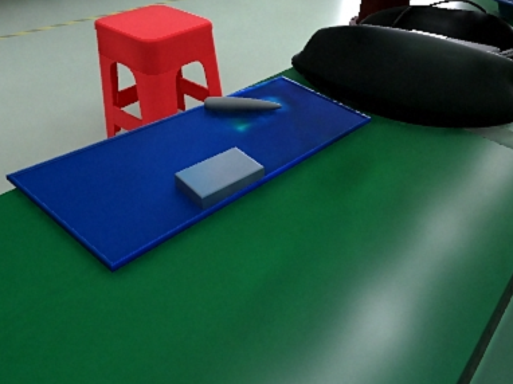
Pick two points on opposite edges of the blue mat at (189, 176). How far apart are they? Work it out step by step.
Actual size: about 31.6 cm
Endpoints: (57, 224), (363, 114)
Size in pixels = sqrt((363 - 57)^2 + (224 - 114)^2) = 325 px
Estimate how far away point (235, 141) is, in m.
0.413
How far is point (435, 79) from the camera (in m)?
0.452
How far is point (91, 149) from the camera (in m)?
0.388
